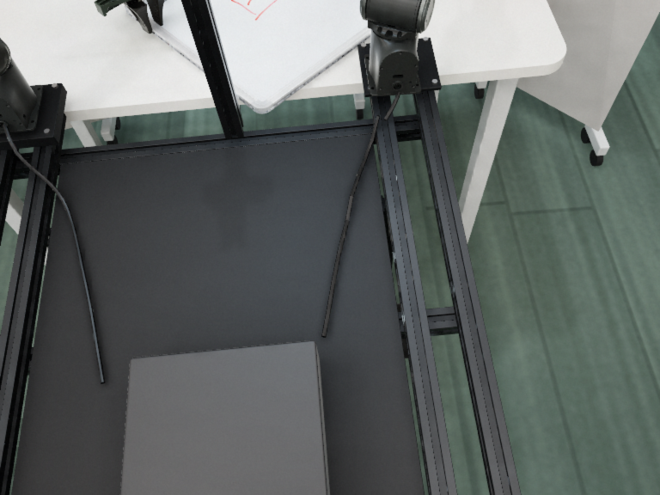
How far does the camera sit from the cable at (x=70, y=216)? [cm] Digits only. 92.0
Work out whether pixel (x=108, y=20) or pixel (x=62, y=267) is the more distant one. pixel (x=108, y=20)
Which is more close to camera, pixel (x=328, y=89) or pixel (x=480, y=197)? pixel (x=328, y=89)
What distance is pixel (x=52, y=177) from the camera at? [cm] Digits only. 96.0
